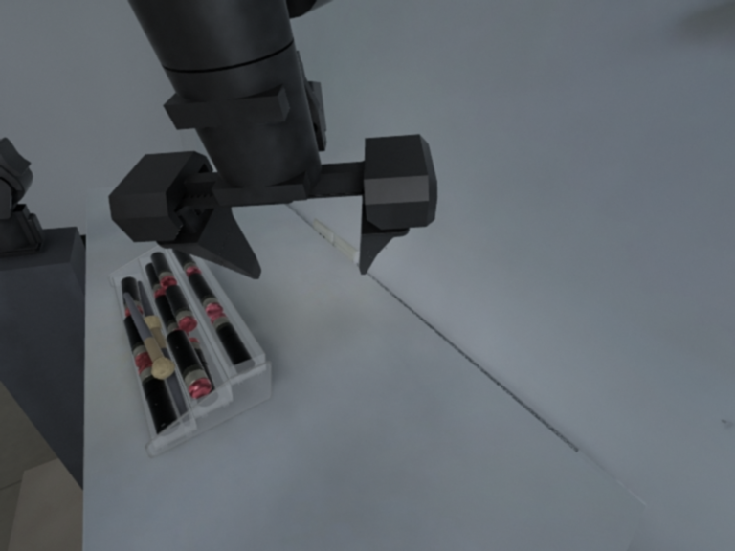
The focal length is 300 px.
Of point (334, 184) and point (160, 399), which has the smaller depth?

point (334, 184)

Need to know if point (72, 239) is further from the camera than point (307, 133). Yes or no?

Yes.

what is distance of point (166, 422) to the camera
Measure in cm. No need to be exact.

27

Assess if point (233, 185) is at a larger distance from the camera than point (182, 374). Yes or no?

No.

